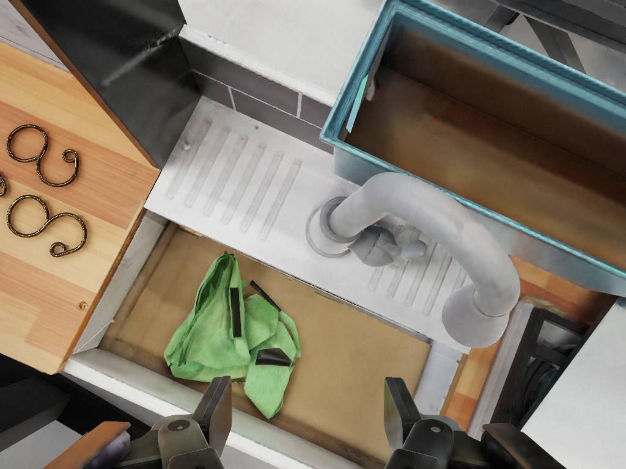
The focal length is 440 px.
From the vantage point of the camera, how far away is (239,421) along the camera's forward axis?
419 millimetres

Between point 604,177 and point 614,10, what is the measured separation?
0.435 meters

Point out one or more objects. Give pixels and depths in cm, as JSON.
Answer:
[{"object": "faucet handle", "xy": [377, 256], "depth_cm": 34.0}, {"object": "green towel", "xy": [262, 342], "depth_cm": 46.3}, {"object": "metal hook", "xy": [41, 130], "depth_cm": 39.0}]

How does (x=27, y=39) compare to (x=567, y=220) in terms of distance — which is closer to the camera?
(x=567, y=220)

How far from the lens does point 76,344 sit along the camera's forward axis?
1.263ft

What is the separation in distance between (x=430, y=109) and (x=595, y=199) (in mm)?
135

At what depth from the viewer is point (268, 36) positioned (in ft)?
3.391

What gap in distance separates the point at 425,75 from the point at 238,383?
34.2 centimetres

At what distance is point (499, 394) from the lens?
0.382 metres

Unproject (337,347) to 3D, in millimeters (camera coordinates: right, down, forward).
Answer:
(27, 125, 480)

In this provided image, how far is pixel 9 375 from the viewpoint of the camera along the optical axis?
860 millimetres

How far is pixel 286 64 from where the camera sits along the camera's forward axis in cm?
102.8

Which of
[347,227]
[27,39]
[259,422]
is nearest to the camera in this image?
[347,227]

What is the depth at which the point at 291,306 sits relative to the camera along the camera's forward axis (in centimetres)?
48.6

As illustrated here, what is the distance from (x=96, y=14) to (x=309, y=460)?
383 millimetres

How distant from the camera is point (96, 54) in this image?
23.8 cm

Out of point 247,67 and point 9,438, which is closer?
point 247,67

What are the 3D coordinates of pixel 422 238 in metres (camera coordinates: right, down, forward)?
(0.102, 0.004, 0.407)
